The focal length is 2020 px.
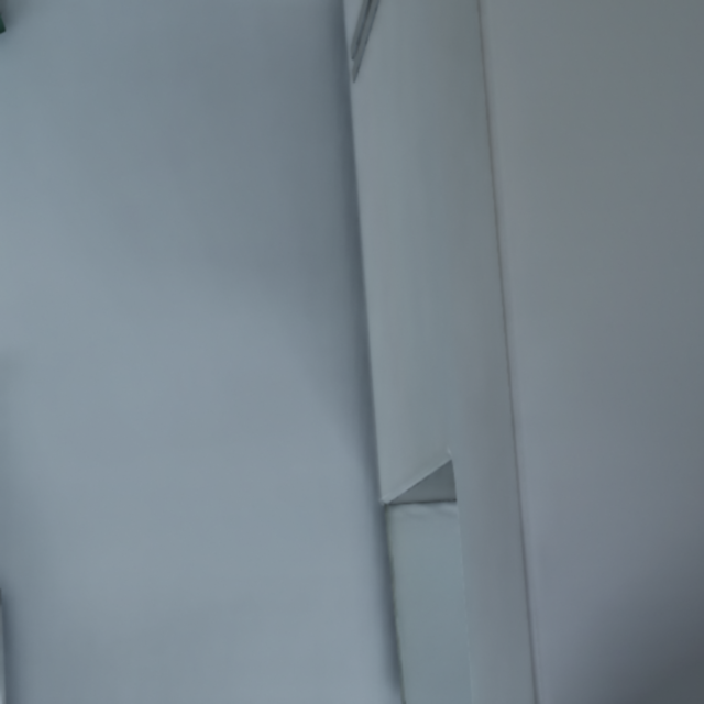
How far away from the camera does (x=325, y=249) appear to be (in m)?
0.93

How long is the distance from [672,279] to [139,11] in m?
0.46

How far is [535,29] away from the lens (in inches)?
21.82

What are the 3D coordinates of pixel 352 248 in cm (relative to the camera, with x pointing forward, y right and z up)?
(93.3, 0.0, 4.8)

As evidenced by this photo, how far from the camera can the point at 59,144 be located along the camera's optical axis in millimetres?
929

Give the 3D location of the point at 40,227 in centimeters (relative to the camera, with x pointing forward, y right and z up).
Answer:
(92.3, -14.2, 5.7)

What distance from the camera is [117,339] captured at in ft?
3.01

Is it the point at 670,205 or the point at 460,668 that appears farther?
the point at 460,668

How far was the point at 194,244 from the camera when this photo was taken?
0.93 meters

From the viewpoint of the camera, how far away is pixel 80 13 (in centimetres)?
93.8

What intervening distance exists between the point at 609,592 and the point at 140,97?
0.47m

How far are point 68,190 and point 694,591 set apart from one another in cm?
46.9

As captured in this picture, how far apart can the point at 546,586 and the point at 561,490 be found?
26mm

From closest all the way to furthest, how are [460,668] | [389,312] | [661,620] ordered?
[661,620]
[389,312]
[460,668]

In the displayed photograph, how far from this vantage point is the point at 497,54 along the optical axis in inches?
21.74

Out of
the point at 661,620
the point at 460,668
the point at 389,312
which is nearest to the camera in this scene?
the point at 661,620

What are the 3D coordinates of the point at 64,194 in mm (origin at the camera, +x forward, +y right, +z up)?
(926, -132, 72)

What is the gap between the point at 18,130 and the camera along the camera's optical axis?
3.045ft

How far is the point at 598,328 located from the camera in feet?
1.78

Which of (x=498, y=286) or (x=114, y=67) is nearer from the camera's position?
(x=498, y=286)

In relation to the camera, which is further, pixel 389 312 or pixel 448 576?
pixel 448 576

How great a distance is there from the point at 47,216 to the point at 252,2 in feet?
0.46

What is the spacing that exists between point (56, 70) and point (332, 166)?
0.442 ft
